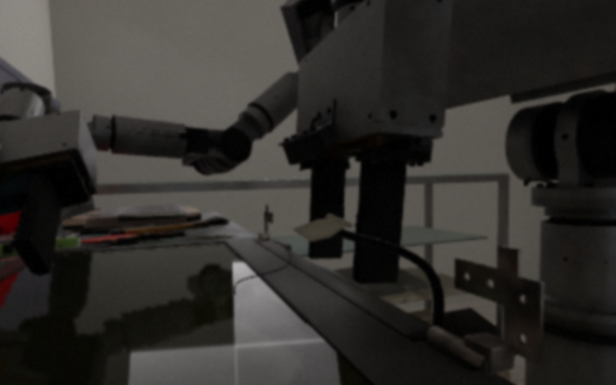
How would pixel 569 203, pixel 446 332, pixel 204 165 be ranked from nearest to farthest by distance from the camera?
pixel 446 332 < pixel 569 203 < pixel 204 165

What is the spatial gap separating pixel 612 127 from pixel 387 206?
369 millimetres

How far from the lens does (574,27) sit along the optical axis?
0.428 metres

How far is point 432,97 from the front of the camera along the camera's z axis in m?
0.225

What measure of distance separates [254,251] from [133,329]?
18.9 centimetres

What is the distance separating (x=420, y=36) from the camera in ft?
0.727

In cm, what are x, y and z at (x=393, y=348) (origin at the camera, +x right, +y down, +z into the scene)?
(3.1, 5.9, 14.1)

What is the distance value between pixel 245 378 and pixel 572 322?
19.93 inches

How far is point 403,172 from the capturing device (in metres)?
0.248

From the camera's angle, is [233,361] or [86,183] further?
[86,183]

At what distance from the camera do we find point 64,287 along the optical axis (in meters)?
0.231

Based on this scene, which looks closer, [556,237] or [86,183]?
[86,183]

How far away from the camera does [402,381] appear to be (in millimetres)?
118

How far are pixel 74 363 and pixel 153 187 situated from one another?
1.079 meters

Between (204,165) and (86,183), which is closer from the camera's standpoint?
(86,183)

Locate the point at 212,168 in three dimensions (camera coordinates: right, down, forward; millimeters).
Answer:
(-167, -40, 622)

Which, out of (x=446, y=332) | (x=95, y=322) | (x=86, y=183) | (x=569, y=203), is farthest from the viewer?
(x=569, y=203)

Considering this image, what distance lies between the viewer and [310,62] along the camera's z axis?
318mm

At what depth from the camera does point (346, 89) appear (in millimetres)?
253

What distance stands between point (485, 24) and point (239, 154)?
0.374 meters

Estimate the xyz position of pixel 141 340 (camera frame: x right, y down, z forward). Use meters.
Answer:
(-0.072, 0.063, 0.149)

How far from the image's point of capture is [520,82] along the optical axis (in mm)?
488

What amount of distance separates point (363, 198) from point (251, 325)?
111 mm
